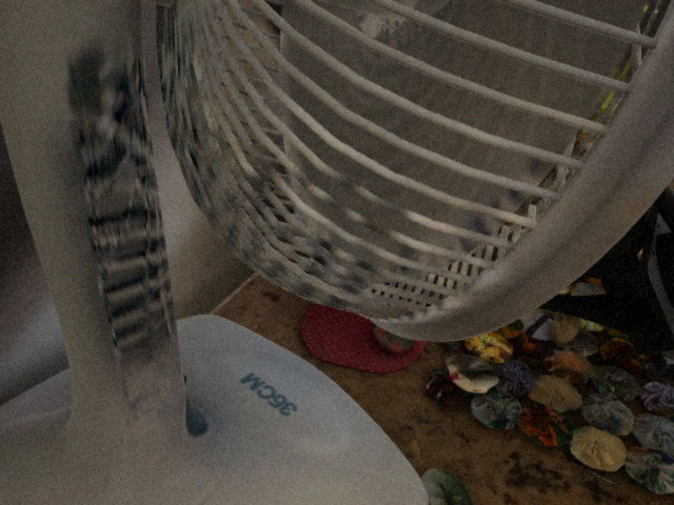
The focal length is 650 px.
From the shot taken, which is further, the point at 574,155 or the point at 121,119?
the point at 121,119

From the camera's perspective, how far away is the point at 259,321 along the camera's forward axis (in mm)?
535

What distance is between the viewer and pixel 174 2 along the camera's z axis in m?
0.243

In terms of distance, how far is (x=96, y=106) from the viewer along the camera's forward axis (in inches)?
9.20

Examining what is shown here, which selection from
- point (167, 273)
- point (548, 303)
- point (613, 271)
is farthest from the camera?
point (548, 303)

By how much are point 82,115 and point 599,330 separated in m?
0.452

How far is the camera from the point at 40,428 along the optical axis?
37.0cm

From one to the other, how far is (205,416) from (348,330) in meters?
0.176

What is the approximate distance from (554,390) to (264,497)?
242mm

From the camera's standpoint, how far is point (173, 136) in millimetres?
270

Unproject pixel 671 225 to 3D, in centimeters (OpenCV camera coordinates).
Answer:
(22.4, -1.8, 43.5)

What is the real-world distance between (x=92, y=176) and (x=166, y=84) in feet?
0.167

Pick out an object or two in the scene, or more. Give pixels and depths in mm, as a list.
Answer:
- white desk fan (414, 139): 251 mm
- fabric yo-yo (558, 327): 511 mm

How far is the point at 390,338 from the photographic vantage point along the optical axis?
1.640ft

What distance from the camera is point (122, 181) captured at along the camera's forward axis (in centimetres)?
25.5

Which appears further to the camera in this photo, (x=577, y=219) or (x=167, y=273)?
(x=167, y=273)

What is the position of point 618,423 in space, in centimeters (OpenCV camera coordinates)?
(19.7, 12.0, 45.4)

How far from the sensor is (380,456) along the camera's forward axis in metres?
0.393
